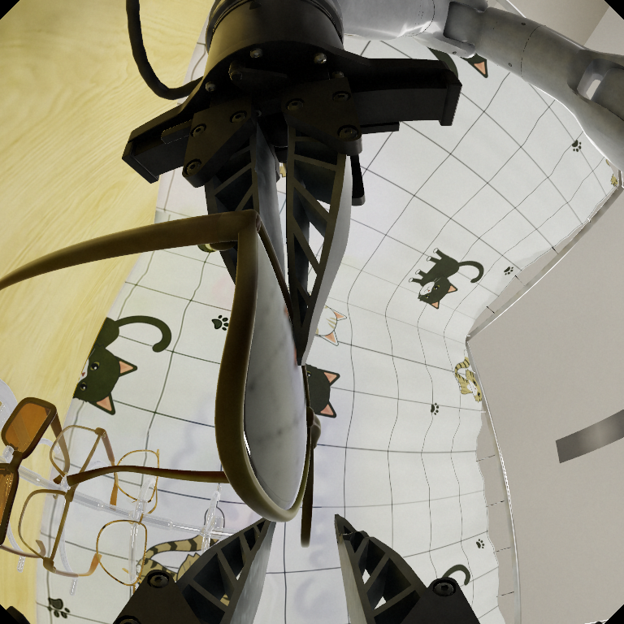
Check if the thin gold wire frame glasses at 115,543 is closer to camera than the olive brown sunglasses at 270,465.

No

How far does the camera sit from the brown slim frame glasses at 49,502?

4.6 inches

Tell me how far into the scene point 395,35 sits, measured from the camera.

7.2 inches

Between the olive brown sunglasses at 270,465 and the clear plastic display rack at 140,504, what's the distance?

7.5 inches

